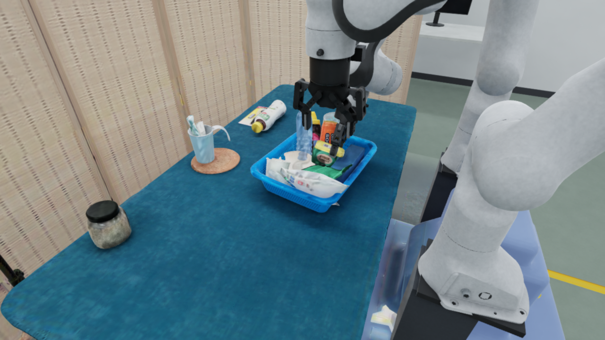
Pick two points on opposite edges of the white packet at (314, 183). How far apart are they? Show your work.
Real size ~ 17.3 cm
Opposite edges: (280, 172), (342, 192)
Size in pixels = sqrt((342 - 280)**2 + (192 - 172)**2) = 65 px
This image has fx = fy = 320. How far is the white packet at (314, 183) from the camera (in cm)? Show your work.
Depth = focal length * real size / size in pixels = 320 * 17.3 / 65 = 85.2 cm
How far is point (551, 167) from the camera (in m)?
0.42
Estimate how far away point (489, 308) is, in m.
0.64
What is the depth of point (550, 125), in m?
0.43
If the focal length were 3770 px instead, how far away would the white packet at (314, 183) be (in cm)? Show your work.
Depth = focal length * real size / size in pixels = 3770 * 17.3 / 65 = 1003.4 cm
